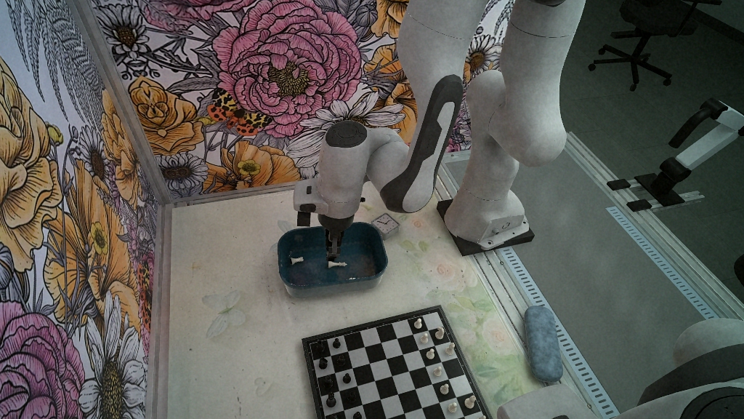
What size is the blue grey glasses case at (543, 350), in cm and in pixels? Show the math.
Actual size ≈ 16.1 cm
Edge pixels: (536, 305), (549, 382)
Apparent size = √((549 - 536)² + (382 - 305)²) = 78 px
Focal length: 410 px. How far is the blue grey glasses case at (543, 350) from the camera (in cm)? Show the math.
Depth = focal length × actual size / apparent size = 410 × 16.1 / 78 = 84.6 cm
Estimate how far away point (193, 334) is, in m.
0.848
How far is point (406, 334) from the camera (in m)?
0.865
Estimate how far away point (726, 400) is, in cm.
18.2
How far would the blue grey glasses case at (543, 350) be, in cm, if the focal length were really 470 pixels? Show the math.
Depth = focal length × actual size / apparent size = 470 × 16.1 / 78 = 97.0 cm
